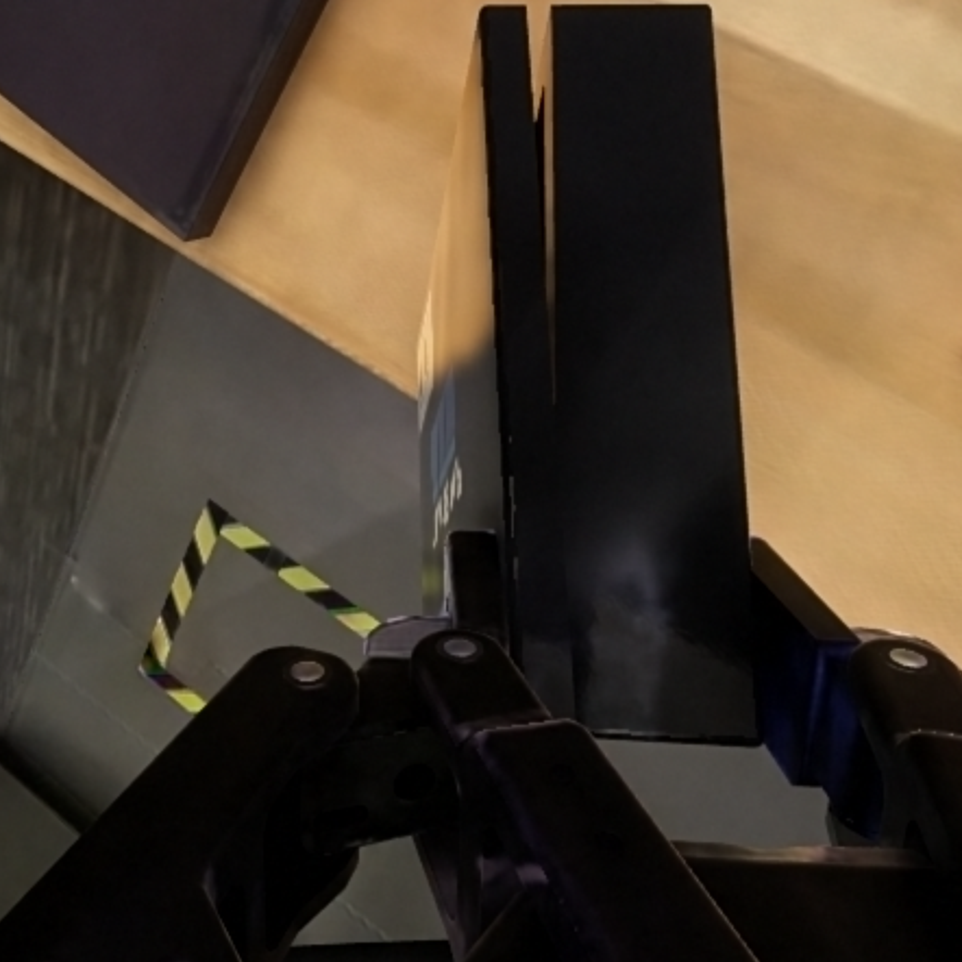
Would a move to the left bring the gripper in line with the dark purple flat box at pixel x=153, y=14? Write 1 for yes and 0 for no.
1
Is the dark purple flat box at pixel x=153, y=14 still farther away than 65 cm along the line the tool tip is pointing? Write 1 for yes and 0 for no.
0
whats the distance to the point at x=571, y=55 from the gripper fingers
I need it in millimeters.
94 mm
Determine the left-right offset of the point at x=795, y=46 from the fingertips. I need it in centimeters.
right: 9.3 cm
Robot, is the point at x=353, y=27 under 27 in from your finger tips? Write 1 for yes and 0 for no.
1
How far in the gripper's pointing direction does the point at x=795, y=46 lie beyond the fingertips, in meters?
0.185 m
